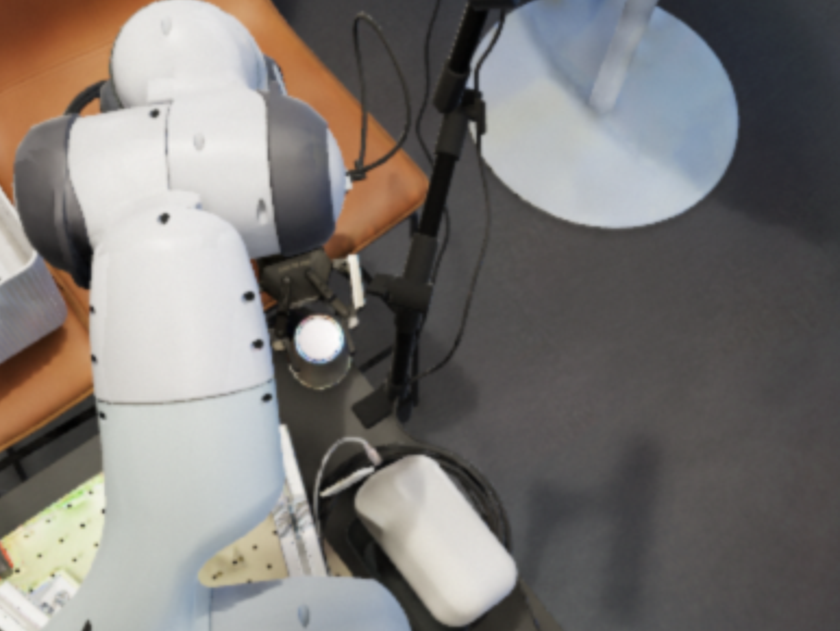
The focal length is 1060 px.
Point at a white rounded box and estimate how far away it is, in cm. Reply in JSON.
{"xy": [408, 549], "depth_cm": 103.1}
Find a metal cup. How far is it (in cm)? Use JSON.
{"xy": [312, 336], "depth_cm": 113.5}
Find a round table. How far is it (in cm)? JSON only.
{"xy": [593, 131], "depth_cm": 223.8}
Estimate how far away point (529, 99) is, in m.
2.253
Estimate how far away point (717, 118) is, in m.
2.276
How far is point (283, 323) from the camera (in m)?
1.140
